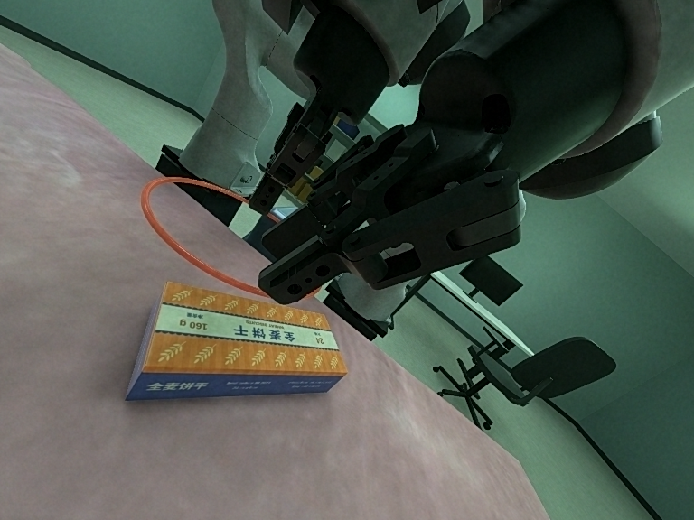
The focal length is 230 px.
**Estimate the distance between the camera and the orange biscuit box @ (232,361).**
0.197 meters

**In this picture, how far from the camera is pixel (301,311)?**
0.314 meters

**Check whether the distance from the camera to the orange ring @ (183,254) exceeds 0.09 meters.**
yes

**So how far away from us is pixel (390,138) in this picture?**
0.121 meters

